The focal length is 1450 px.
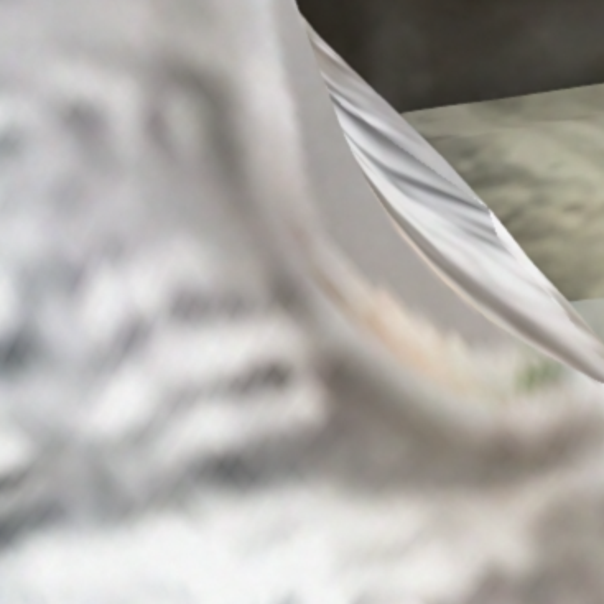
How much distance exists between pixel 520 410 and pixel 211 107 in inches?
1.27

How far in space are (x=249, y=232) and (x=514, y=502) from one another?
0.088ft

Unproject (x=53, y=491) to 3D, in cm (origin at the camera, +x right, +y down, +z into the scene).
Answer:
(-1.7, 1.3, 9.7)

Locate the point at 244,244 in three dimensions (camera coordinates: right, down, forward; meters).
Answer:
(-0.004, -0.004, 0.104)

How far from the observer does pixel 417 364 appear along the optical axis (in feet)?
0.33

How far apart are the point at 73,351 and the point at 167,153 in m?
0.02

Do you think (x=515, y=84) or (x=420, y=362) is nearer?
(x=420, y=362)

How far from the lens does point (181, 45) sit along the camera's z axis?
0.11 metres

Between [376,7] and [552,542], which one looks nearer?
[552,542]

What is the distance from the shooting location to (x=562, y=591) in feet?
0.32

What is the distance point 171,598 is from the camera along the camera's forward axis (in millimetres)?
94

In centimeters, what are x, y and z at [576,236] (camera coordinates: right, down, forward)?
(2.7, -0.6, 14.4)

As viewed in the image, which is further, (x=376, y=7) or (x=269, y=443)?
(x=376, y=7)

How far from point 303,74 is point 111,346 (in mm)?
26

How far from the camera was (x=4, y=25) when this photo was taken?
110 mm

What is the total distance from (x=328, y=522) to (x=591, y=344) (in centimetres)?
2.6

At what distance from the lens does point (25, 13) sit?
111 millimetres

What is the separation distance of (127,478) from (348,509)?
15 mm

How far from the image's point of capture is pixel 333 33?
208 millimetres

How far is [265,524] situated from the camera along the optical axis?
0.316 ft

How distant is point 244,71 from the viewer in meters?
0.11
